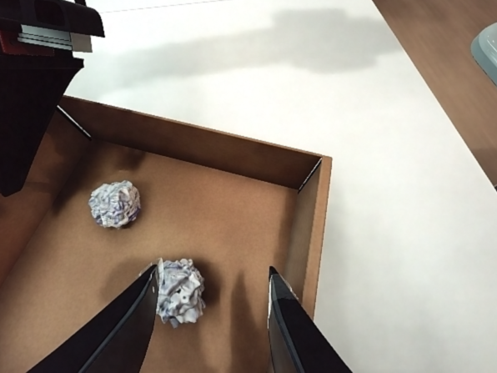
(1) Relative to the gripper's current aim, how far over and up or down is pixel <167, 82>? Reply in plain English.
Solution: About 67mm to the left and 73mm up.
(2) depth of pixel <339, 217>
Reply in plain English.
Solution: Somewhere near 182mm.
(3) To point the jaws dead-on at pixel <298, 91>, how much should they move horizontally and vertically in the gripper's own frame? Reply in plain English.
Solution: You'd go 69mm to the right and 65mm up.
(4) Estimate depth: pixel <167, 82>. Reply in plain English.
Solution: It's about 245mm away.
(5) Estimate how much forward motion is left before the fingertips draw level with pixel <298, 91>. Reply in plain English.
Solution: It's 177mm.
(6) To center the gripper on pixel <339, 217>, go left or right? Reply in plain English.
Solution: My answer: right.
